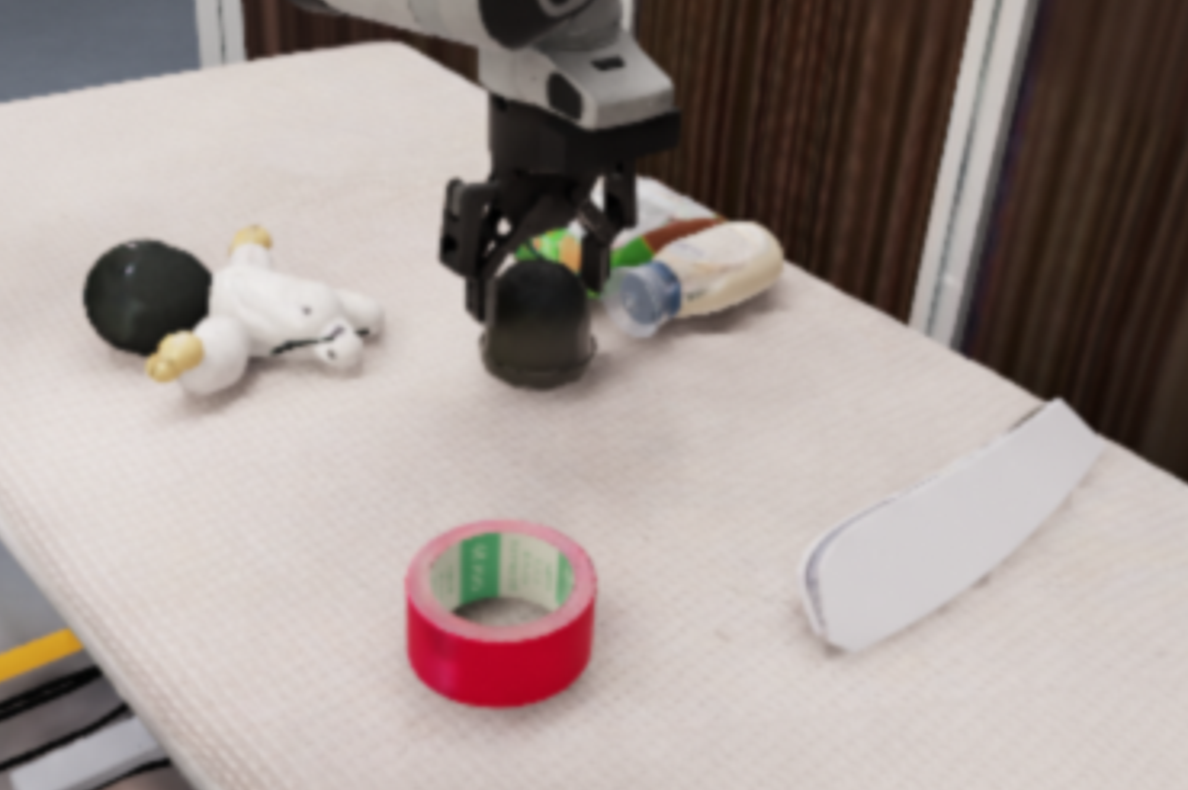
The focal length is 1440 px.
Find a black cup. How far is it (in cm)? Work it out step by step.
Pixel: (553, 322)
Endpoints: (536, 257), (536, 372)
Size in pixels = 372 - 257 = 115 px
Actual size: about 8.1 cm
Depth = focal length * actual size / size in pixels = 1440 * 8.1 / 115 = 101.4 cm
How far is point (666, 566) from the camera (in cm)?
84.8
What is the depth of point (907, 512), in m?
0.860
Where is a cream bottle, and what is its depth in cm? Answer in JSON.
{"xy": [720, 255], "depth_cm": 108.8}
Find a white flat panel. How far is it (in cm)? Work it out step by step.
Pixel: (1016, 486)
Endpoints: (924, 478), (982, 577)
Size in pixels = sqrt((982 - 924)^2 + (577 - 478)^2) = 115 px
Actual size: about 6.9 cm
Depth = focal length * actual size / size in pixels = 1440 * 6.9 / 115 = 86.4 cm
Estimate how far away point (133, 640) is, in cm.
75.2
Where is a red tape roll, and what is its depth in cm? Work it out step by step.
Pixel: (537, 653)
Endpoints: (405, 614), (593, 614)
Size in pixels = 593 - 405 = 188 px
Actual size: about 9.5 cm
Depth = focal length * actual size / size in pixels = 1440 * 9.5 / 188 = 72.8 cm
